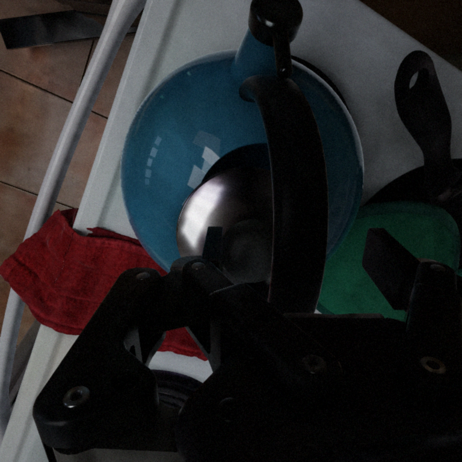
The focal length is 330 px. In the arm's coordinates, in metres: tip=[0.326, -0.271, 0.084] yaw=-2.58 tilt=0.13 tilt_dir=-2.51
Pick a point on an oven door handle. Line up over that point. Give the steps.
Oven door handle: pixel (89, 95)
Going straight down, the gripper lands at: (270, 209)
Error right in the image ≈ -0.151 m
Error up in the image ≈ 0.063 m
Image right, in the arm's axes = (cos(yaw), sin(yaw)) = (cos(-2.58), sin(-2.58)) = (-0.846, -0.533)
Image up, in the arm's axes = (-sin(yaw), cos(yaw)) = (0.533, -0.846)
Move = error right · image right + error up · image up = -0.151 · (-0.846, -0.533) + 0.063 · (0.533, -0.846) = (0.161, 0.027) m
New position = tip + move = (0.326, -0.271) + (0.161, 0.027) = (0.487, -0.244) m
Distance to move = √(0.161² + 0.027²) = 0.163 m
Lined up already (within 0.02 m)? 0.163 ≥ 0.02, so no
